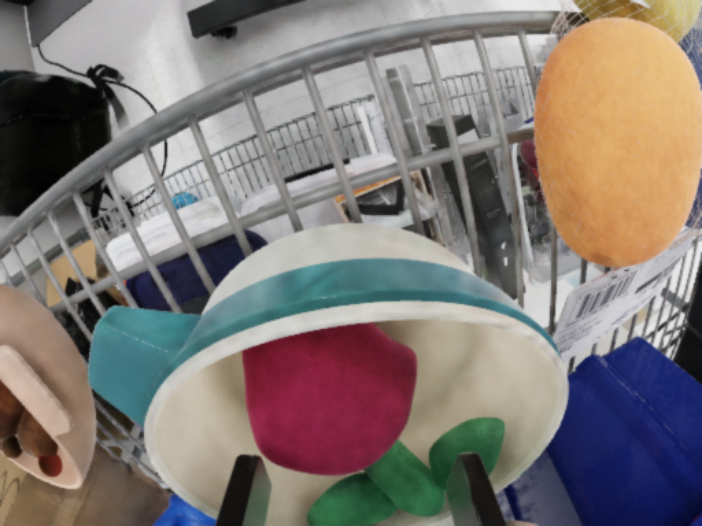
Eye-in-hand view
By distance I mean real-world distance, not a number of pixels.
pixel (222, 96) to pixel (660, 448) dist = 0.22 m.
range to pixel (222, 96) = 0.08 m.
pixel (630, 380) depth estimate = 0.12 m.
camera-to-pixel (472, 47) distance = 0.69 m.
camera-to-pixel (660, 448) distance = 0.08 m.
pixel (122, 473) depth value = 0.16 m.
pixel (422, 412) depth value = 0.15 m.
